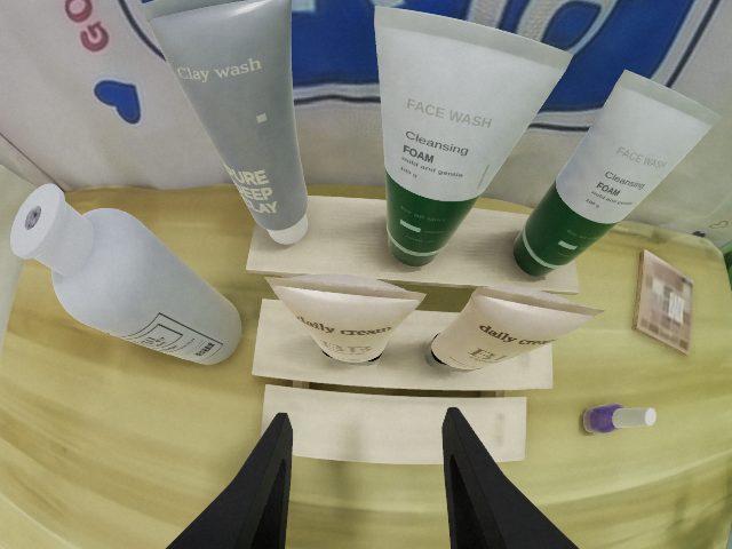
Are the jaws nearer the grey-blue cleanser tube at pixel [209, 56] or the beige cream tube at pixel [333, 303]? The closer one is the beige cream tube.
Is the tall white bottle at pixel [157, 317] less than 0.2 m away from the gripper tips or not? Yep.
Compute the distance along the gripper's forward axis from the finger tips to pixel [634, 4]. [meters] It's 0.127 m.
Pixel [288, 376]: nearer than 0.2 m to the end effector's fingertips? Yep.
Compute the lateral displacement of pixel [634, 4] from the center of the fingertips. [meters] 0.158 m right, roughly.
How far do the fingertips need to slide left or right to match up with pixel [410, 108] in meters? From here, 0.013 m right.
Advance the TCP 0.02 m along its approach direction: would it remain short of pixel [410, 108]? Yep.
